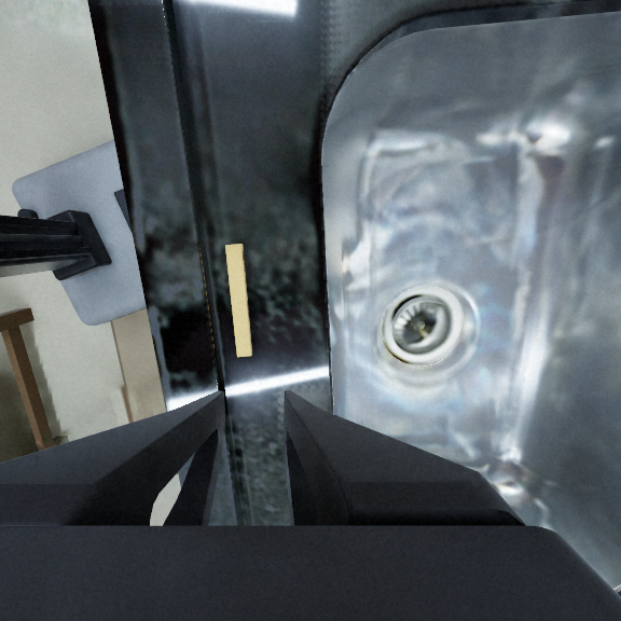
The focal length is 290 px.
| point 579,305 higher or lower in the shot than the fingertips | higher |
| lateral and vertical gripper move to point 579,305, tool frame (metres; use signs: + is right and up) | [0.372, -0.018] |
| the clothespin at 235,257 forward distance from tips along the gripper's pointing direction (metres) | 0.096 |
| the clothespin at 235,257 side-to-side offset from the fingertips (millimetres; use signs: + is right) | -17 |
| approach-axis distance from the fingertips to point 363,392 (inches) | 10.7 |
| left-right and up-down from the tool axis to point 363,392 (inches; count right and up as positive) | [5.4, -5.9] |
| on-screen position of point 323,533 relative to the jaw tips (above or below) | below |
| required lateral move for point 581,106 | right |
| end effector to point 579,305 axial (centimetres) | 24.1 |
